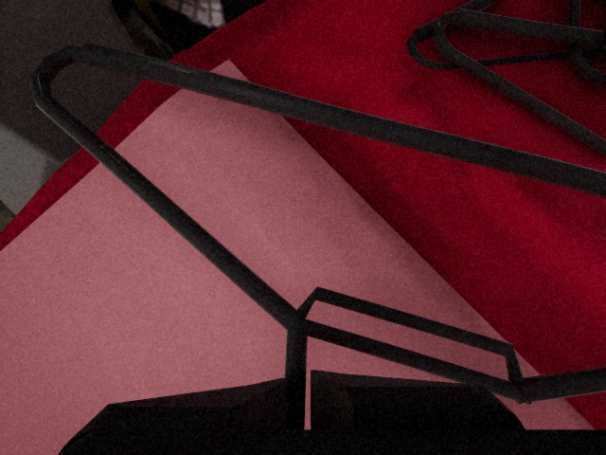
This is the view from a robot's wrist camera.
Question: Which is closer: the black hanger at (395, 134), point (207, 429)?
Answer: point (207, 429)

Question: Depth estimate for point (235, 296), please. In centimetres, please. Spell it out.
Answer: eighteen centimetres

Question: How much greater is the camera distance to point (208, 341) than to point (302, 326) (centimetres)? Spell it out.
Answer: six centimetres

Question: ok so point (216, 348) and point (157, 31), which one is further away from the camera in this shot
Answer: point (157, 31)

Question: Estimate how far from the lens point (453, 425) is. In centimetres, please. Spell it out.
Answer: four centimetres

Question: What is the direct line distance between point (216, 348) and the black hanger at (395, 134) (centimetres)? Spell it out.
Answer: thirteen centimetres

